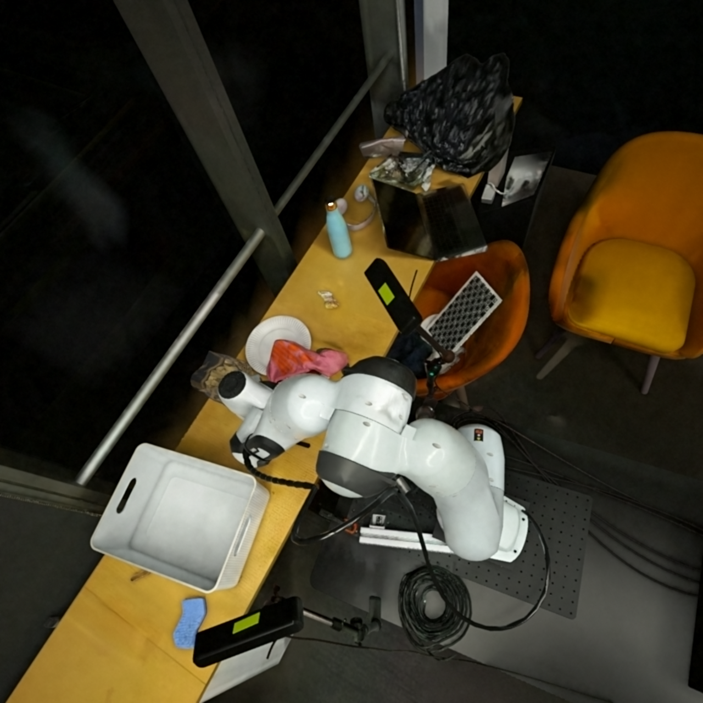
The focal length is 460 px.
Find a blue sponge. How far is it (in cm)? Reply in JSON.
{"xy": [192, 614], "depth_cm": 122.7}
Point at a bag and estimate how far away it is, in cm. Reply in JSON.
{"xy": [435, 121], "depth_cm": 178.3}
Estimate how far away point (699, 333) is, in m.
1.646
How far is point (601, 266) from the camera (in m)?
1.831
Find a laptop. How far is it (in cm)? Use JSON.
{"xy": [416, 226], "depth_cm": 166.2}
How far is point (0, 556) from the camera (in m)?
1.086
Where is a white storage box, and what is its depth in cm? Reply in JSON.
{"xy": [208, 541], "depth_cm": 131.2}
